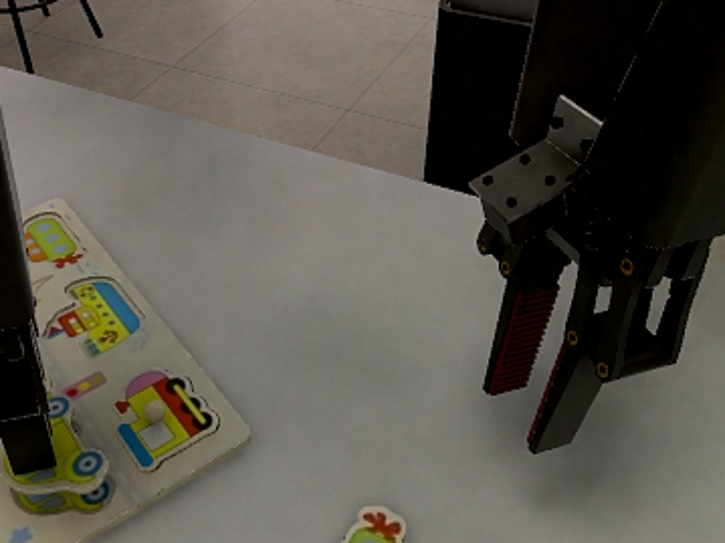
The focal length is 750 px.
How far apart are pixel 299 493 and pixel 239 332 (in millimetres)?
134

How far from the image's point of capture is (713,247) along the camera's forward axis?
169.9cm

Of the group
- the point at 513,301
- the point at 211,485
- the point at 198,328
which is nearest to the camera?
the point at 513,301

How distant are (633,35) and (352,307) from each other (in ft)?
1.012

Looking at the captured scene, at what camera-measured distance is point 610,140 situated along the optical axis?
0.891 feet

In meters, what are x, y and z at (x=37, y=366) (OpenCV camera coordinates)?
(-0.139, 0.040, 0.305)

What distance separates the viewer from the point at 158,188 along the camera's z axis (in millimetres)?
629

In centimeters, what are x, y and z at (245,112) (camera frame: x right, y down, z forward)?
(-33.2, -44.4, 209.8)

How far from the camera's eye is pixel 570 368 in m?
0.329

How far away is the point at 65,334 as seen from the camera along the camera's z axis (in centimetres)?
50.3

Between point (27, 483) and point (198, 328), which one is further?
point (198, 328)

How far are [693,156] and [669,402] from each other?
27.1 centimetres

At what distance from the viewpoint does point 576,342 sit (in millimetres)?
314

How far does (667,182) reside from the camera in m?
0.253

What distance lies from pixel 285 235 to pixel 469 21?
328 millimetres

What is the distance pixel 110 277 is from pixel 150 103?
1717mm

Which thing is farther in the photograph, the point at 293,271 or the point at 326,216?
the point at 326,216

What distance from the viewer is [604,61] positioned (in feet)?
0.877

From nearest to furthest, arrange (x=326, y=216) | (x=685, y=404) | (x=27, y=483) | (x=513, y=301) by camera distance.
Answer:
(x=513, y=301) → (x=27, y=483) → (x=685, y=404) → (x=326, y=216)

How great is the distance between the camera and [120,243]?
1.896 feet

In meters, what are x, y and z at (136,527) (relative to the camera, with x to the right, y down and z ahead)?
(-0.128, 0.145, 0.403)

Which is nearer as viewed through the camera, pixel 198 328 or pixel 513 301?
pixel 513 301

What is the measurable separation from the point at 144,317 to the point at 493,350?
257mm
